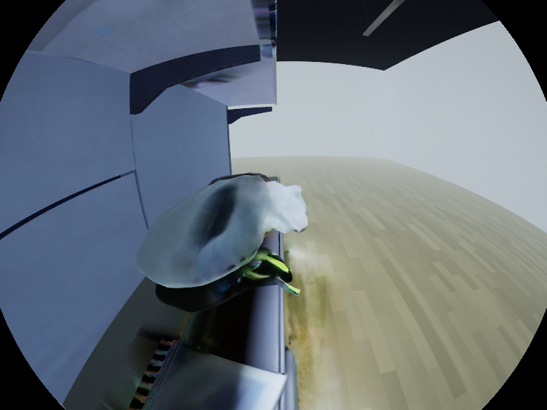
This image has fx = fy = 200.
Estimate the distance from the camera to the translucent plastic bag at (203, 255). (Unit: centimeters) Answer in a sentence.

The depth at the translucent plastic bag at (203, 255) is 23.7 centimeters.

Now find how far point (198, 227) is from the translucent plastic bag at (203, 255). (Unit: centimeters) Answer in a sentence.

Measured point to point, the translucent plastic bag at (203, 255) and point (198, 227) are 4.5 centimeters apart.

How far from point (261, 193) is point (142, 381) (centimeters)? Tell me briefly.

Straight-line distance, point (142, 381) to point (261, 193): 30.2 centimeters.

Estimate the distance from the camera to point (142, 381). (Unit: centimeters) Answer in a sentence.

Point (142, 381) has a depth from the camera of 12.6 centimeters.

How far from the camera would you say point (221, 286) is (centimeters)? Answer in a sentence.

The camera sees point (221, 286) at a depth of 30.8 centimeters.

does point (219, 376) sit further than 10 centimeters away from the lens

yes

